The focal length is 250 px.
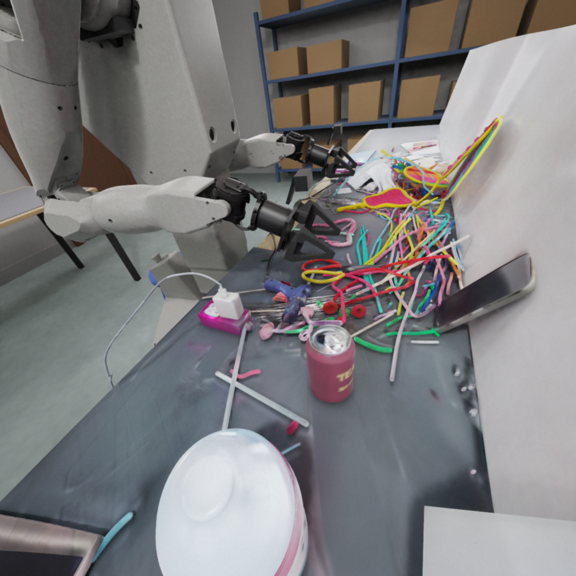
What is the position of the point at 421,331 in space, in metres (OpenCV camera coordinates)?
(0.241, 0.079, 0.454)

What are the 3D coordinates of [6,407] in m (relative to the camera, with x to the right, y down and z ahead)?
(-1.470, 0.623, 1.312)

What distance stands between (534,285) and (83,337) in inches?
84.65

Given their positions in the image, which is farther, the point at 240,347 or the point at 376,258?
the point at 376,258

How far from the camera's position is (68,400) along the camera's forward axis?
1.298 meters

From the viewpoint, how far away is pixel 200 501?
0.403 ft

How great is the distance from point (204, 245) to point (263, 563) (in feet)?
2.458

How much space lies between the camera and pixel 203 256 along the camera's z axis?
0.808 meters

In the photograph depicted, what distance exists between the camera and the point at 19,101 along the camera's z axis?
427mm

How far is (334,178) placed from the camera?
113.7 centimetres

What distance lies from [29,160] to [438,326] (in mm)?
846

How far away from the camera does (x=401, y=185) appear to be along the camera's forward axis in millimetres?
977

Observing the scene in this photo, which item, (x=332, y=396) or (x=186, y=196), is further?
(x=186, y=196)

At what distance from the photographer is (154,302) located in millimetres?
1851

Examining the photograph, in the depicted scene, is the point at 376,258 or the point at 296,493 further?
the point at 376,258

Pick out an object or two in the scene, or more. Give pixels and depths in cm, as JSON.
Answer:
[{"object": "pink fan", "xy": [394, 195], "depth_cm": 90.2}, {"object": "black rectangular slab", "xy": [502, 287], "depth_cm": 35.8}, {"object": "draped white sheet", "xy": [379, 173], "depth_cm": 99.5}, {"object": "red can", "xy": [324, 349], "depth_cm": 31.9}]

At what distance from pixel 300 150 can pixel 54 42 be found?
609 mm

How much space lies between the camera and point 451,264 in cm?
60.2
